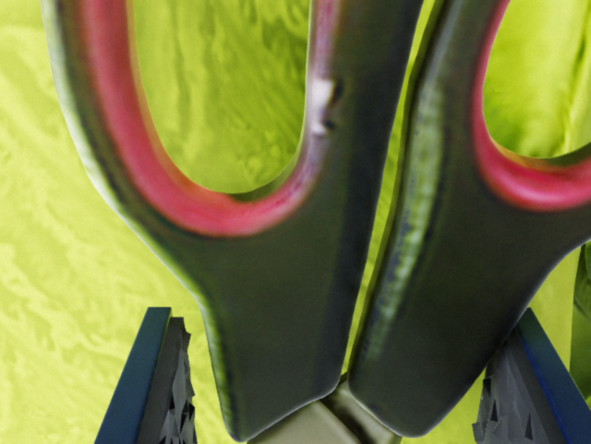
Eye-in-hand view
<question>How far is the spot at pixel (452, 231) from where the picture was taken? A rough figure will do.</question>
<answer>Approx. 3 in.</answer>
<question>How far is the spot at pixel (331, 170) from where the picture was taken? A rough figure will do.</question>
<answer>Approx. 3 in.</answer>
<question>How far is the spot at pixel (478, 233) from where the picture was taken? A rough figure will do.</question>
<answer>Approx. 3 in.</answer>
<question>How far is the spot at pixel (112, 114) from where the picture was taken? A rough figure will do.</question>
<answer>Approx. 3 in.</answer>
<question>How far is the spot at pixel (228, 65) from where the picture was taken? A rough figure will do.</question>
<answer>Approx. 5 in.</answer>
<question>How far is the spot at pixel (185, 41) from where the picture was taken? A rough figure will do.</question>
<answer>Approx. 4 in.</answer>
